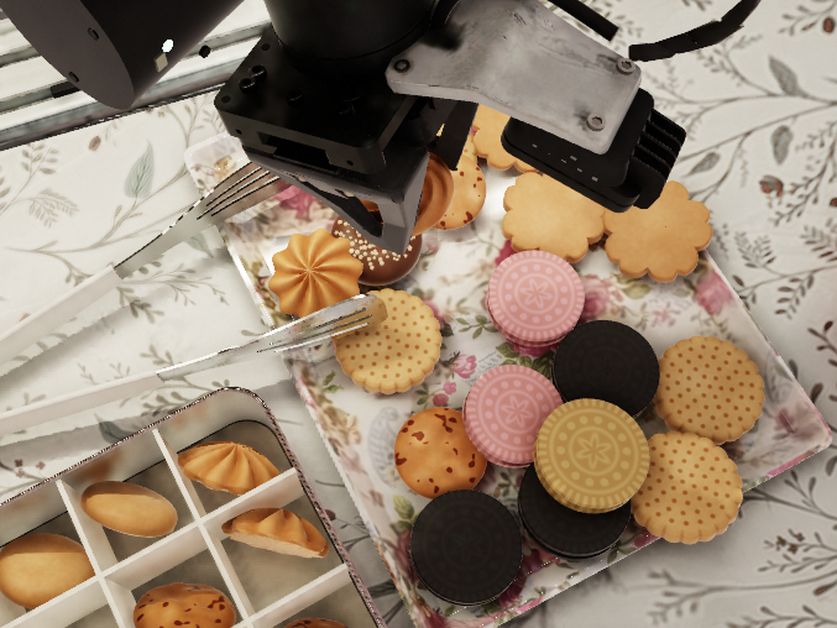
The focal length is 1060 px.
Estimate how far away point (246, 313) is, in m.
0.526
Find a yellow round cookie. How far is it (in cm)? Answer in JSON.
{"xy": [395, 359], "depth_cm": 50.1}
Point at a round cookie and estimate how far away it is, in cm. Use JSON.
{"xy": [690, 498], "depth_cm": 46.5}
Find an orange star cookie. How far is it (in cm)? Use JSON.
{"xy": [309, 278], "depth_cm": 50.5}
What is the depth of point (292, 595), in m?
0.424
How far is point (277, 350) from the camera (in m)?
0.493
